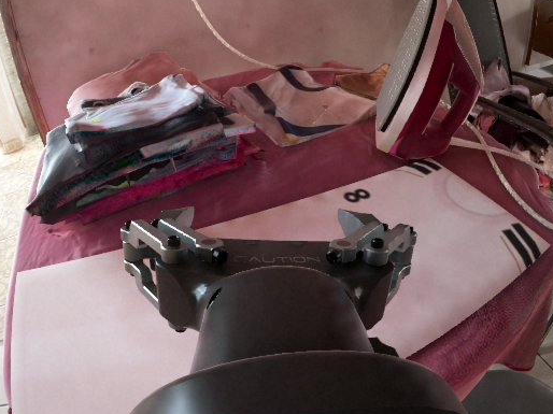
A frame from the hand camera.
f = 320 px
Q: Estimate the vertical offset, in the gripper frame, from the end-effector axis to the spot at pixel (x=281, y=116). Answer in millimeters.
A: up: 64
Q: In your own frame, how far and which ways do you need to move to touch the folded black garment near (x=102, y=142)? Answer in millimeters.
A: left: 157, up: 43 and forward: 68
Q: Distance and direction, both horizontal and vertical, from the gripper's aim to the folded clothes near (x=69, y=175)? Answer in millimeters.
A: left: 195 and up: 10
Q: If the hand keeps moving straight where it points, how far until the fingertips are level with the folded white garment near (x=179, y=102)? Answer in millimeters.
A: 150
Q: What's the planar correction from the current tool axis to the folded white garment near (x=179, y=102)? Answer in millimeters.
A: left: 97 and up: 82
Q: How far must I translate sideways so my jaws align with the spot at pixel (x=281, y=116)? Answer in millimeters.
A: right: 30
